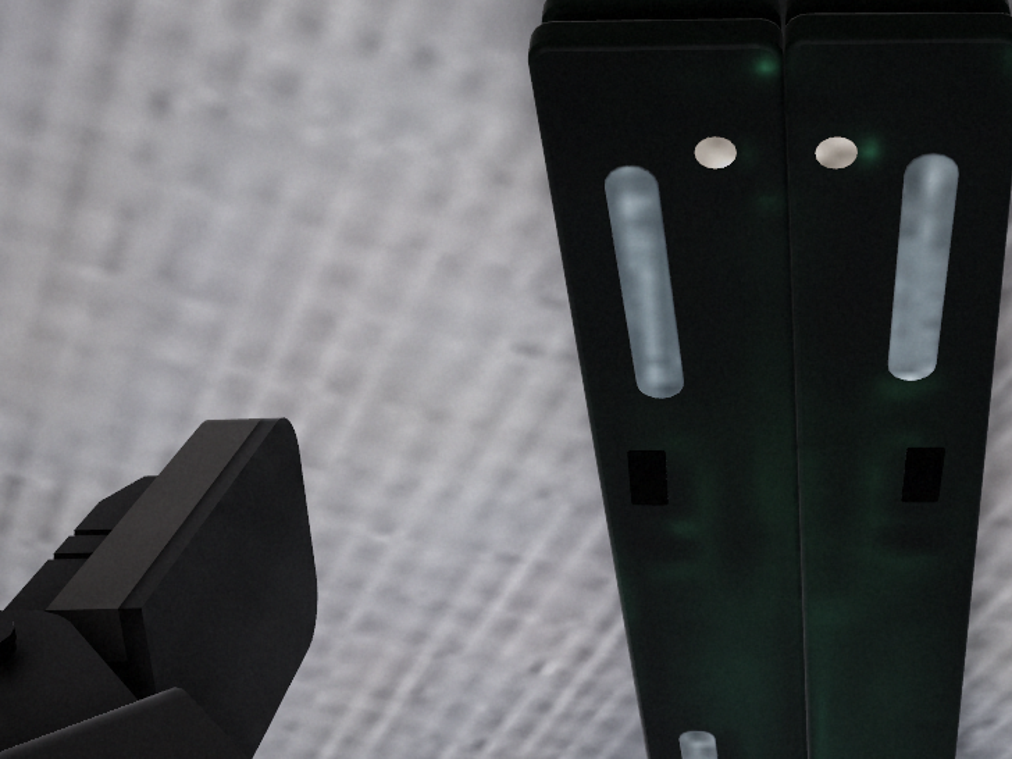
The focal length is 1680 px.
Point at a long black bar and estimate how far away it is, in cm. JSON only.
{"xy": [755, 177], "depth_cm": 22.0}
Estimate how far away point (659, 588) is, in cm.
28.9
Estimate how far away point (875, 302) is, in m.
0.237
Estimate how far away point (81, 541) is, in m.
0.132
